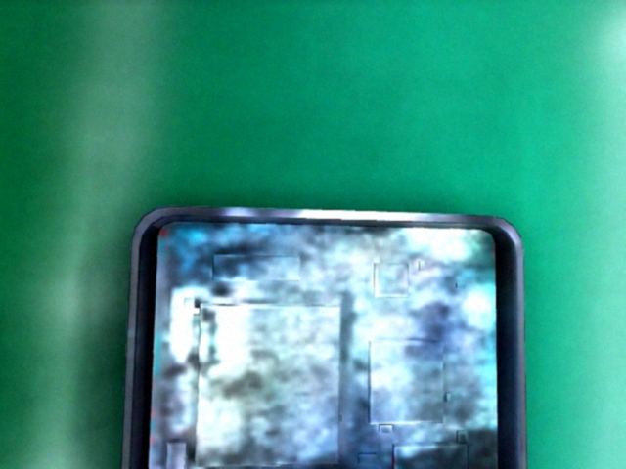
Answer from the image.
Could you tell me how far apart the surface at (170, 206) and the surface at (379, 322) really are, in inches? That's roughly 1.8 inches.
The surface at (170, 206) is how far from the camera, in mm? I'd say 88 millimeters.
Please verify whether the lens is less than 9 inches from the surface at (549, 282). yes
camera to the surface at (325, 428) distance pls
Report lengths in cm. 9.0 centimeters or so.
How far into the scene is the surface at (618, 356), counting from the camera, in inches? The depth is 4.4 inches.
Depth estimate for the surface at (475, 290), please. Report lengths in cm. Around 9.7 centimeters.
